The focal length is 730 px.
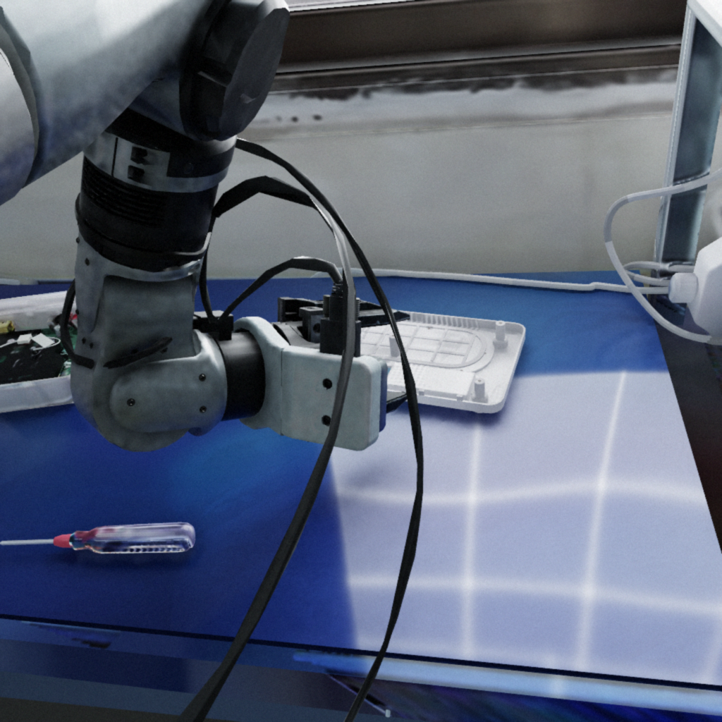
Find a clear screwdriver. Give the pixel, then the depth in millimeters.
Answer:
[108,543], 445 millimeters

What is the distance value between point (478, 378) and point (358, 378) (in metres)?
0.174

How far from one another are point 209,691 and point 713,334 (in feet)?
1.624

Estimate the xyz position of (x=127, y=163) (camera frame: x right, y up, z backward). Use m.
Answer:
(-0.094, 0.080, -0.296)

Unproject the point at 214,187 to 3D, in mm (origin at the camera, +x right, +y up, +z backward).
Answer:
(-66, 78, -329)

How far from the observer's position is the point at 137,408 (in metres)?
0.360

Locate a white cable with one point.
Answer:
(640, 300)

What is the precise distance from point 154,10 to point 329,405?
20.3 centimetres

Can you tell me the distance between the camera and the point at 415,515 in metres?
0.327

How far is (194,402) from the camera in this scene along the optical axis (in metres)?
0.376

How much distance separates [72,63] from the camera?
19.0 cm

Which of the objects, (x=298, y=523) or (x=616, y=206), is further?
(x=616, y=206)

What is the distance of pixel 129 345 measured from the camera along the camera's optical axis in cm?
35.5

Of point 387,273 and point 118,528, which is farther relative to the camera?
point 387,273

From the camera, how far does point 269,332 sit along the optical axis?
0.403 m

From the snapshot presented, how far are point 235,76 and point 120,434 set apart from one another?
0.617 feet

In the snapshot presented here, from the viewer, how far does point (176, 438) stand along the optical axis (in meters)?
0.381

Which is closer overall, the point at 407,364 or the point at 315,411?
the point at 407,364

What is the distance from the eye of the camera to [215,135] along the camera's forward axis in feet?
0.927
